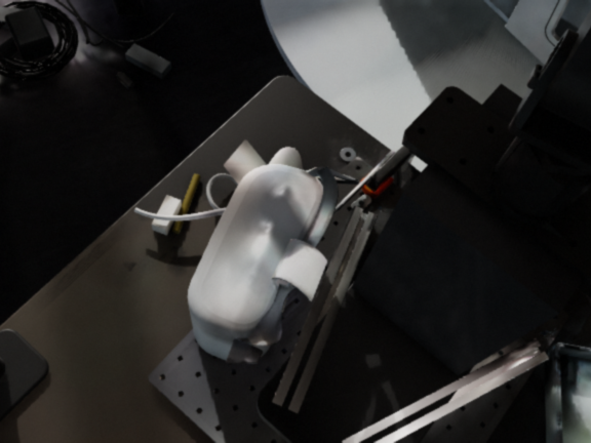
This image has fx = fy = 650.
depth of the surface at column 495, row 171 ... 48.5 cm
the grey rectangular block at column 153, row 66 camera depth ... 191.3 cm
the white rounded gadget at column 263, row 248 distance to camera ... 59.1 cm
